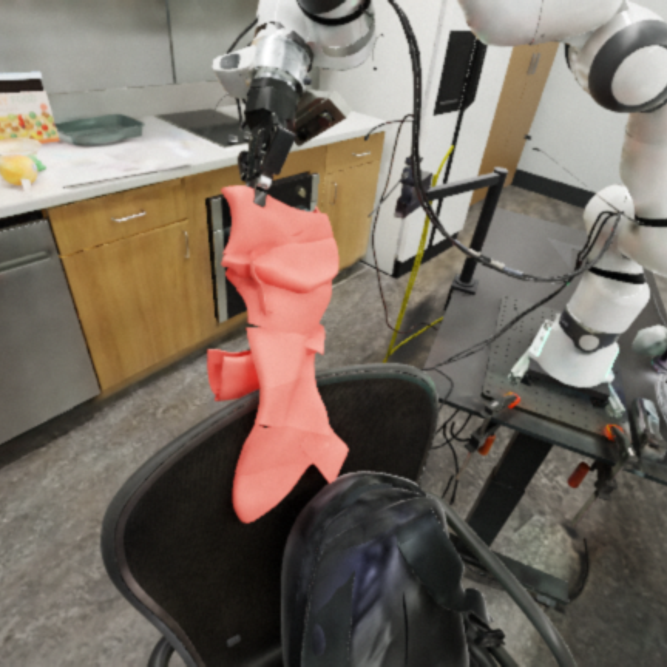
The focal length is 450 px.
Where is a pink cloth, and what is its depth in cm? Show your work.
Location: (274, 272)
Opposite edges: (266, 199), (282, 498)
Apparent size = √((282 − 266)² + (498 − 199)²) = 299 px
Physical size ≈ 42.9 cm
Distance from the camera = focal length × physical size ÷ apparent size = 450 × 42.9 ÷ 299 = 64.6 cm
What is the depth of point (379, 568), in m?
0.63
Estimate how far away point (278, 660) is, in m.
0.85
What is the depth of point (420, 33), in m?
2.10
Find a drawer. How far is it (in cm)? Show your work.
Location: (71, 237)
Opposite edges: (51, 232), (185, 199)
Apparent size = √((185 − 51)² + (232 − 199)²) = 138 px
Physical size ≈ 45.2 cm
Distance from the camera = focal length × physical size ÷ apparent size = 450 × 45.2 ÷ 138 = 147.4 cm
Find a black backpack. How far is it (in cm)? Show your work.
Location: (363, 587)
Opposite edges: (282, 568), (464, 568)
Apparent size = 464 − 282 = 182 px
Physical size ≈ 26.9 cm
Distance from the camera = focal length × physical size ÷ apparent size = 450 × 26.9 ÷ 182 = 66.5 cm
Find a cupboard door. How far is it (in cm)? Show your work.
Location: (122, 335)
Opposite edges: (78, 324), (196, 287)
Apparent size = √((196 − 78)² + (324 − 287)²) = 124 px
Physical size ≈ 45.6 cm
Distance from the camera = focal length × physical size ÷ apparent size = 450 × 45.6 ÷ 124 = 165.5 cm
